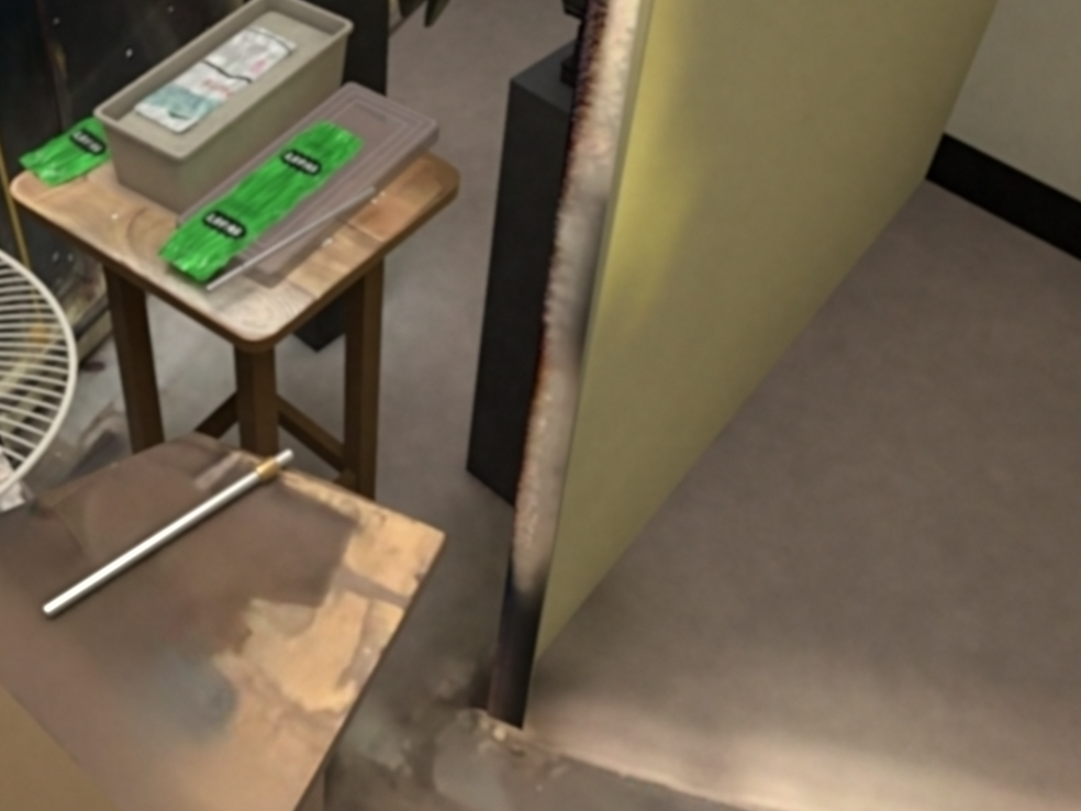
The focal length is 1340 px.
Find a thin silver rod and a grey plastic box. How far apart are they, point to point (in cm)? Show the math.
Thin silver rod: pixel (54, 606), depth ≈ 82.9 cm
Grey plastic box: pixel (240, 129), depth ≈ 130.9 cm
Difference across the image ≈ 33.4 cm
Depth difference = 130.9 - 82.9 = 48.0 cm
Total distance = √(difference across the image² + depth difference²) = √(33.4² + 48.0²) = 58.5 cm
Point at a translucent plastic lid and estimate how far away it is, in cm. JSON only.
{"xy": [397, 135], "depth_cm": 137.9}
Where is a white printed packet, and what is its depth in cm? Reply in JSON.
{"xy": [237, 59], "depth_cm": 137.4}
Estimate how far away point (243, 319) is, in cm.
121.2
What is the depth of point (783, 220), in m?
1.73
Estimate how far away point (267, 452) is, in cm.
143.9
